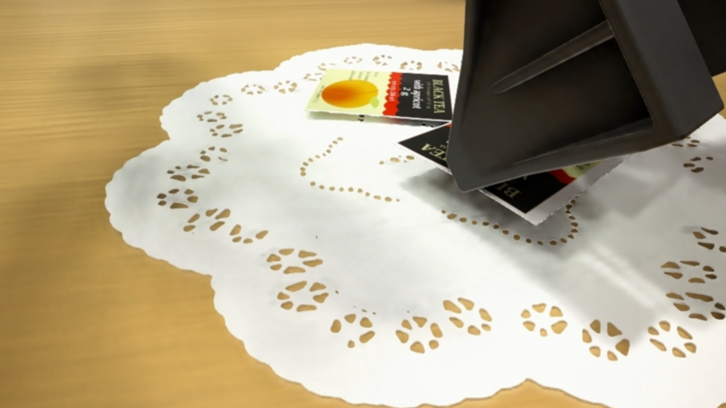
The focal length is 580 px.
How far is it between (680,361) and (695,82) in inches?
2.86

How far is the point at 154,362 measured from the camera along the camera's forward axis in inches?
5.48

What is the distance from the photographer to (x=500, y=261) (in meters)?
0.176

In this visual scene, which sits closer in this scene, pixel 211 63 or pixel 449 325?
pixel 449 325

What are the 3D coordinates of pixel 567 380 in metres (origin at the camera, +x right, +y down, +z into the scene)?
(0.048, 0.042, 0.140)

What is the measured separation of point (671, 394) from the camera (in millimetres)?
139

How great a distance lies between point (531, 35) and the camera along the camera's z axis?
139 mm

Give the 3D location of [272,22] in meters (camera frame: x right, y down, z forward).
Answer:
(-0.058, -0.114, 0.365)

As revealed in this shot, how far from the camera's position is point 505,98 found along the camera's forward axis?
0.499ft

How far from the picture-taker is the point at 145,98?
26.3 cm

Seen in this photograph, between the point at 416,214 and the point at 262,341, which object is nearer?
the point at 262,341

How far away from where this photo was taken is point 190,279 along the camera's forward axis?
0.538 feet

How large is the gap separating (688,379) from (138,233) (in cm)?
15.4

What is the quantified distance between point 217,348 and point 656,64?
0.114m

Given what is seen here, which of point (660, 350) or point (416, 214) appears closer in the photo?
point (660, 350)

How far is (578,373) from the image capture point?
0.142m

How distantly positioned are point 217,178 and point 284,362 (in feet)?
0.290

